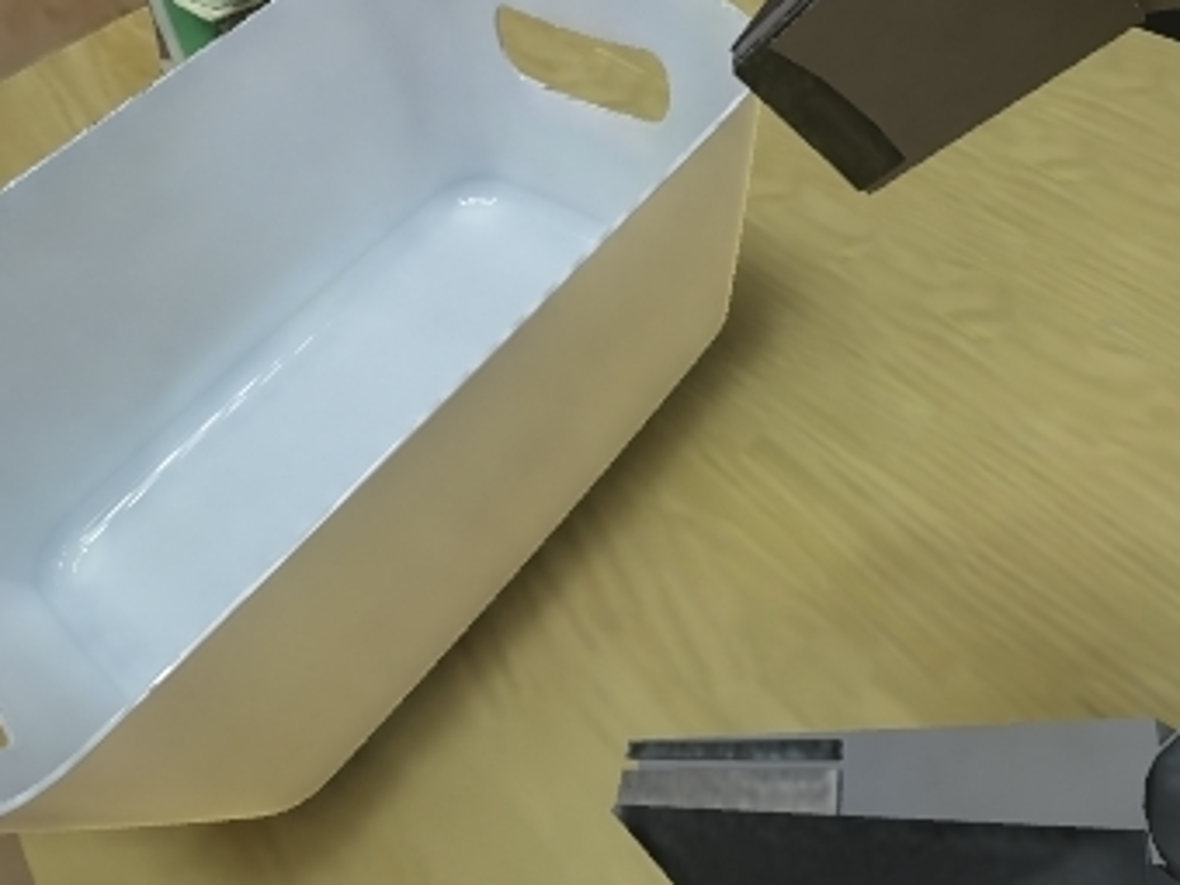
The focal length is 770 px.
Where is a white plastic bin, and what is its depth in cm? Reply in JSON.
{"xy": [227, 504], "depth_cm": 32.2}
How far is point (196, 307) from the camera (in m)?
0.325
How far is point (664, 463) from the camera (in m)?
0.305
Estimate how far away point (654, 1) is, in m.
0.264
